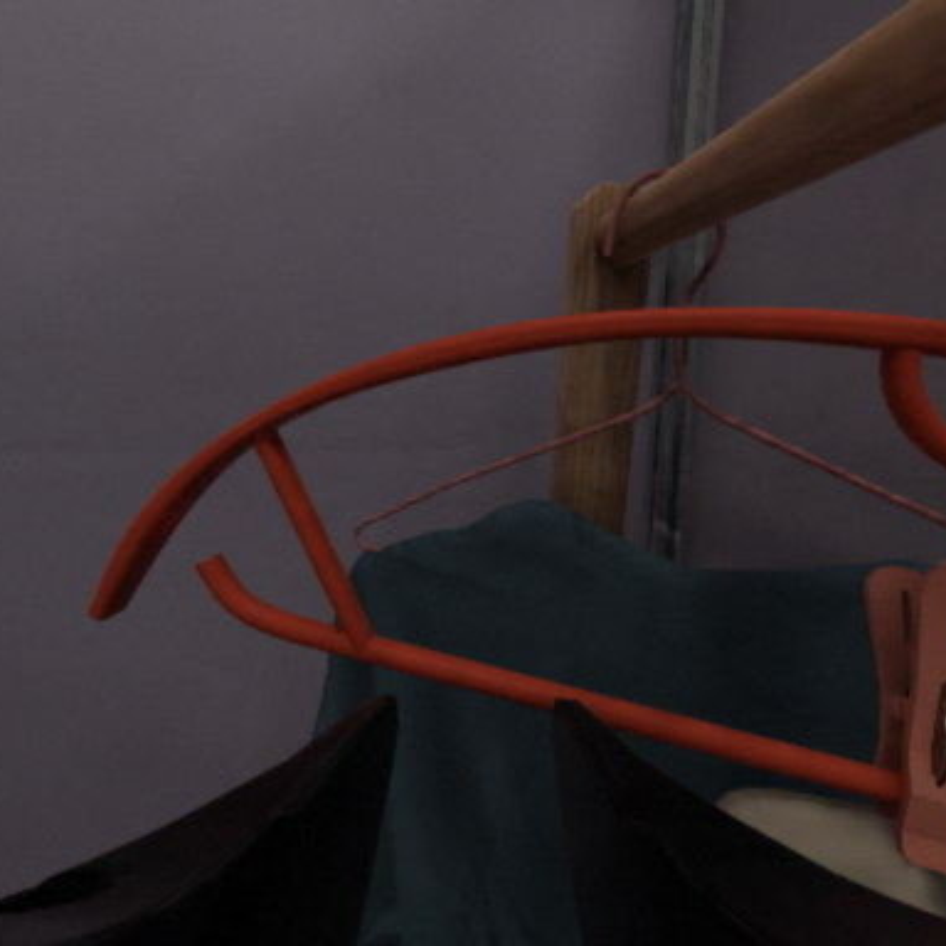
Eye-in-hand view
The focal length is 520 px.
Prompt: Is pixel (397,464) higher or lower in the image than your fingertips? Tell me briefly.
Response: In the image, pixel (397,464) appears higher than the fingertips.

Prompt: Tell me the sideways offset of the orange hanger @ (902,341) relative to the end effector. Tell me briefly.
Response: Best guess: 76mm to the right.

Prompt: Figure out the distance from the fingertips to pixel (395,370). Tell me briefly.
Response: About 70mm straight-line.

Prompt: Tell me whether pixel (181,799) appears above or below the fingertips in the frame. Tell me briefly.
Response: In the frame, pixel (181,799) is below the fingertips.

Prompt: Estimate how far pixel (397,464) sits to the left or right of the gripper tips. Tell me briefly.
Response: For pixel (397,464): 93mm to the left.

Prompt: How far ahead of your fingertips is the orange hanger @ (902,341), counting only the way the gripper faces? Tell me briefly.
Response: 19mm or so.

